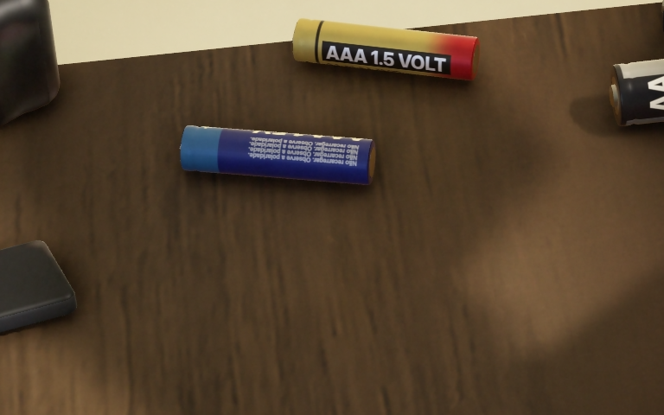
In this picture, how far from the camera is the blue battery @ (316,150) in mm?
590 mm

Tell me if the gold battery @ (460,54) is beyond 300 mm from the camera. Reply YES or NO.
YES

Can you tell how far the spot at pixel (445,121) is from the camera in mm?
611 mm

